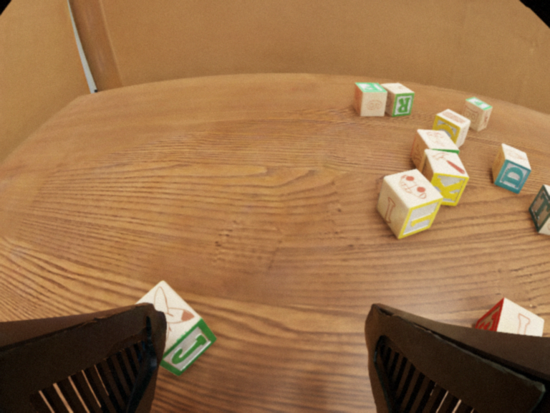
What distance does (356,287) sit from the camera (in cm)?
15.0

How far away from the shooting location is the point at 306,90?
0.352 meters

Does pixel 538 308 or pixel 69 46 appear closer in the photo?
pixel 538 308

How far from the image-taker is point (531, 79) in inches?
12.05

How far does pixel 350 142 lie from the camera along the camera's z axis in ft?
0.836

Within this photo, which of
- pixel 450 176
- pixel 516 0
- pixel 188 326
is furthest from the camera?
pixel 516 0

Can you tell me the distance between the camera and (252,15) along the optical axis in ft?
1.230

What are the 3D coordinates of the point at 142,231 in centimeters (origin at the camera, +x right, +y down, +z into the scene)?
(-9.8, 1.8, 19.0)

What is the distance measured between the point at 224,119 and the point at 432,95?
0.299 m

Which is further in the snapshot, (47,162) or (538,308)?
(47,162)

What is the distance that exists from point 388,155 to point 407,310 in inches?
5.81

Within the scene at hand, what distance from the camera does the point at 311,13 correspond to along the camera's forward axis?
354 millimetres

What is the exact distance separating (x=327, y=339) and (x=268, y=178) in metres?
0.133

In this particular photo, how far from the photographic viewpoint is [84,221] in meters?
0.201

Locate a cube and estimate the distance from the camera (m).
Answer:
[414, 198], 0.154 m

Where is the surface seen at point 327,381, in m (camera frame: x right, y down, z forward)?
(0.025, 0.083, 0.114)

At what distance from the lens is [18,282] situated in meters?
0.156

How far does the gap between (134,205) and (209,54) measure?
35.5 centimetres
